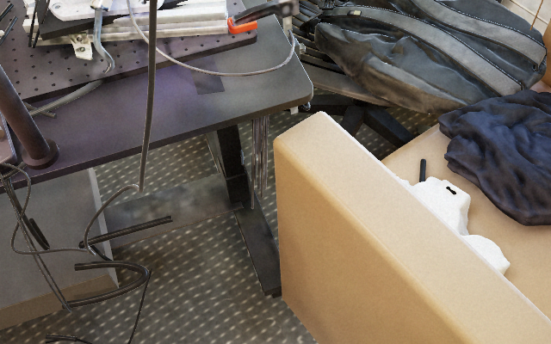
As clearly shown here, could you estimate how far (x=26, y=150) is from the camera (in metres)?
0.78

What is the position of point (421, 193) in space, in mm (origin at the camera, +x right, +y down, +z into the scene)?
(258, 39, 1034)

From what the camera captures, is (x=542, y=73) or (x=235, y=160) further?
(x=235, y=160)

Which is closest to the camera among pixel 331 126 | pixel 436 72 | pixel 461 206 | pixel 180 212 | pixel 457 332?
pixel 457 332

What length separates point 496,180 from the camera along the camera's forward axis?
100.9cm

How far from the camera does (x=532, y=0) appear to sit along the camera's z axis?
1.33 meters

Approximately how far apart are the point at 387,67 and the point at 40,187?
855 millimetres

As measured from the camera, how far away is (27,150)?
77.7 centimetres

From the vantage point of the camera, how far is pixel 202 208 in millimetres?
1446

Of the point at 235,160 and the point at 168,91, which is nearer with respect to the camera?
the point at 168,91

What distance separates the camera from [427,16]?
1.22 m

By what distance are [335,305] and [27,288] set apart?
0.67 metres

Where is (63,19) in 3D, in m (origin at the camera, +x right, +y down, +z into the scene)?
(-0.317, -0.228, 0.872)

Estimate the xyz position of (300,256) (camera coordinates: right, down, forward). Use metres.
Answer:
(0.045, 0.149, 1.029)

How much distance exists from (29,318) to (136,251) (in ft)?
0.98

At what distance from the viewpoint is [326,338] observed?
1.17m

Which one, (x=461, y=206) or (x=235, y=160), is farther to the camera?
(x=235, y=160)

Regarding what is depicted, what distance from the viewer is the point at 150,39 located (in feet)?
0.94

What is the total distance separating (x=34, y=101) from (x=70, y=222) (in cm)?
53.1

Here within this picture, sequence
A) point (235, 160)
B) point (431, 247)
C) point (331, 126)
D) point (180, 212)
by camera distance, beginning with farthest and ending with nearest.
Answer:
point (180, 212), point (235, 160), point (331, 126), point (431, 247)

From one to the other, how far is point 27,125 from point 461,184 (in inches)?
29.37

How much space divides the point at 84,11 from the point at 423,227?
1.903 feet

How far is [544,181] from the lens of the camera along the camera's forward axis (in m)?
0.99
